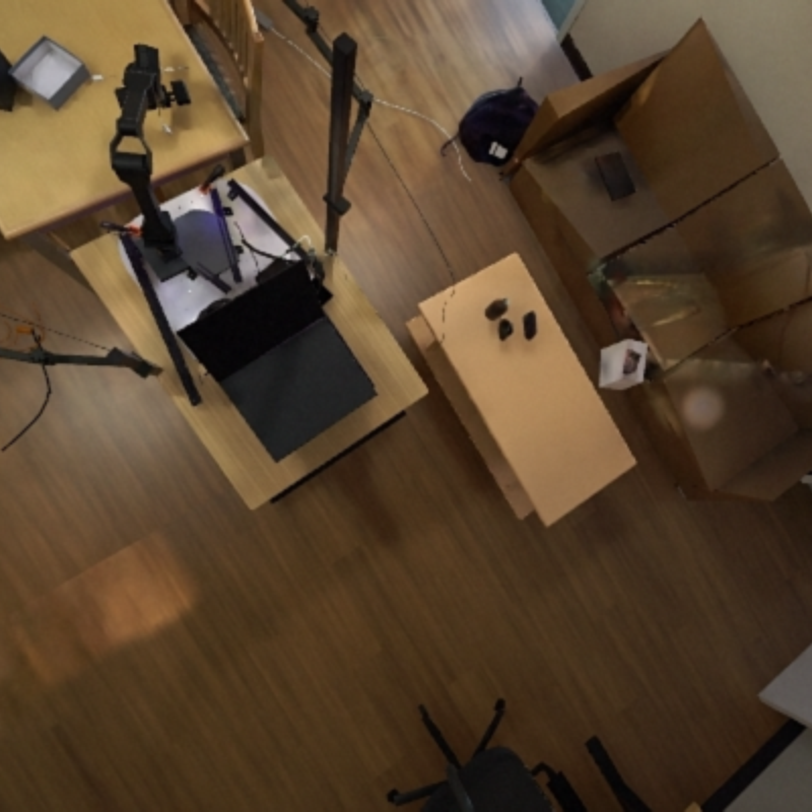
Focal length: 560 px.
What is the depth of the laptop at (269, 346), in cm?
162.1
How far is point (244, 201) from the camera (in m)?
1.795
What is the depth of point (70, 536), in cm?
223.0
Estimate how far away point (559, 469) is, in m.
2.326
